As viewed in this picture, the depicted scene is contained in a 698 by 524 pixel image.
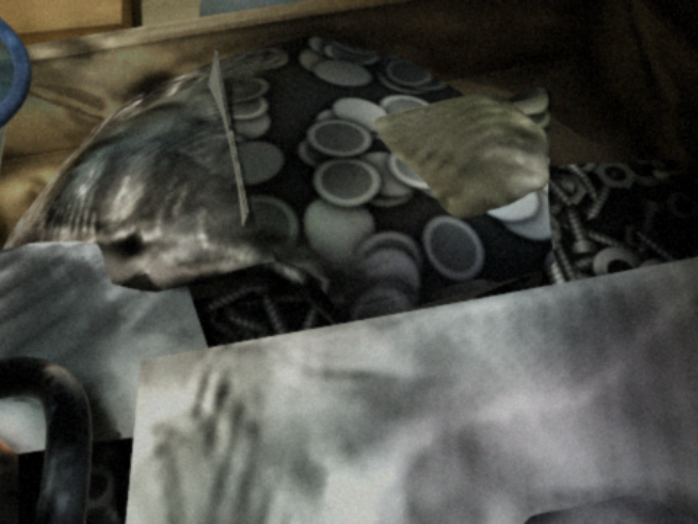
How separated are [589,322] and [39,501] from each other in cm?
10.8

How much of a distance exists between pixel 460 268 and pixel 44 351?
0.098 metres

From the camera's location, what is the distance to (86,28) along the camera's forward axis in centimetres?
27.0

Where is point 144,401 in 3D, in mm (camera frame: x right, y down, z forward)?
(-42, 29, 157)

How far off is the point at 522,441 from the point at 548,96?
0.122 m

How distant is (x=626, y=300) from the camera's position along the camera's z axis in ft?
0.499

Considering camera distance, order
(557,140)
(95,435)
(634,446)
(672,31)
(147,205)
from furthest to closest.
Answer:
(557,140) > (672,31) > (147,205) > (95,435) > (634,446)

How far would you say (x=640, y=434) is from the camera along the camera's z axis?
14.1 cm

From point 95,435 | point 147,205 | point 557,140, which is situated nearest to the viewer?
point 95,435

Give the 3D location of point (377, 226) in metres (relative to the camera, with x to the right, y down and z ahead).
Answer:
(0.007, -0.009, 0.189)

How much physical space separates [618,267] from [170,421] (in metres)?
0.133

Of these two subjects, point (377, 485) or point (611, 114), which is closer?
point (377, 485)

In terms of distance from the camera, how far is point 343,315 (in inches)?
7.16

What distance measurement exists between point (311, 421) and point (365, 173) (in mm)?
72

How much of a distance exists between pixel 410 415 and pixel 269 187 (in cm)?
7.1

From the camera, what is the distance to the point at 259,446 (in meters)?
0.150

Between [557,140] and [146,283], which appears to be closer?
[146,283]

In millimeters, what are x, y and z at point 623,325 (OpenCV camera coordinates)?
(53, 12, 150)

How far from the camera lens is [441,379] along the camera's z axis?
15.0 centimetres

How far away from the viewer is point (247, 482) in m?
0.147

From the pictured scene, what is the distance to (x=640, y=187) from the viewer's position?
0.236 meters

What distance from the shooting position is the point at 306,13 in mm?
240

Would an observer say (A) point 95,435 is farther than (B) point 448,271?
No
